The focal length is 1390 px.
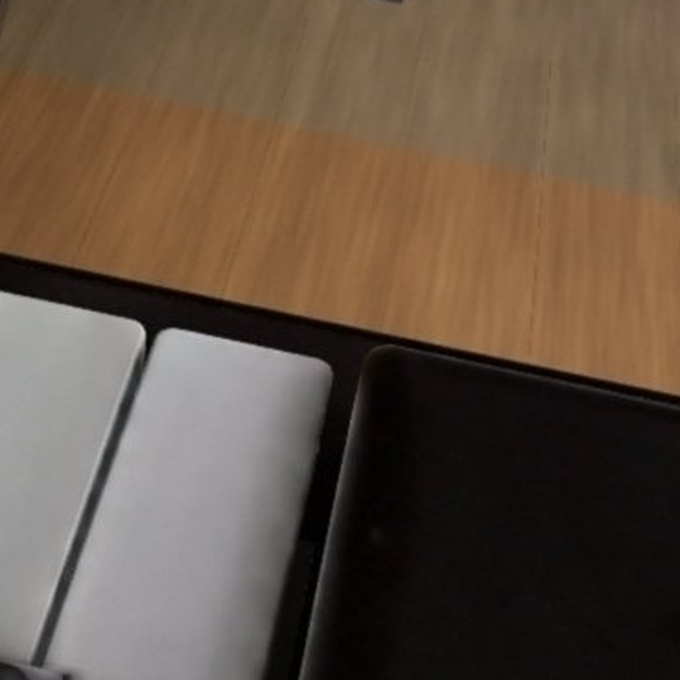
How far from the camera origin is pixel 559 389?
0.531 feet

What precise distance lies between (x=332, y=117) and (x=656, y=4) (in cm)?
47.6

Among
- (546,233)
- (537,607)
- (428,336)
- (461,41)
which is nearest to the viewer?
(537,607)

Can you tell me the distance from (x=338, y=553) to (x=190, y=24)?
1421mm

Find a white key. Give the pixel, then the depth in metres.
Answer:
(139, 597), 0.149 metres

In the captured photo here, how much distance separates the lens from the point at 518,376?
0.163m

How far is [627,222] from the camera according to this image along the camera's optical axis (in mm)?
1372

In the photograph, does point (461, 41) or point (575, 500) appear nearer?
point (575, 500)

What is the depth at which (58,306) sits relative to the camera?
17.4 cm

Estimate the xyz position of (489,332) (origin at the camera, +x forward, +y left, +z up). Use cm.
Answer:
(124.4, -13.2, 0.7)

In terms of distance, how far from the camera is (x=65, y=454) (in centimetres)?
16.0

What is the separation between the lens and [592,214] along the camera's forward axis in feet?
4.504

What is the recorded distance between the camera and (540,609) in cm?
14.2

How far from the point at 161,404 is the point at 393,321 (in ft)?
3.526

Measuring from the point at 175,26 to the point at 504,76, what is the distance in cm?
36.3

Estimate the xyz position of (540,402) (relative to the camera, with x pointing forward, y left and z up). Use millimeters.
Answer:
(160, -23, -7)

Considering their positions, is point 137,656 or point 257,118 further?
point 257,118

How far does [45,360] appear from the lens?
0.551ft
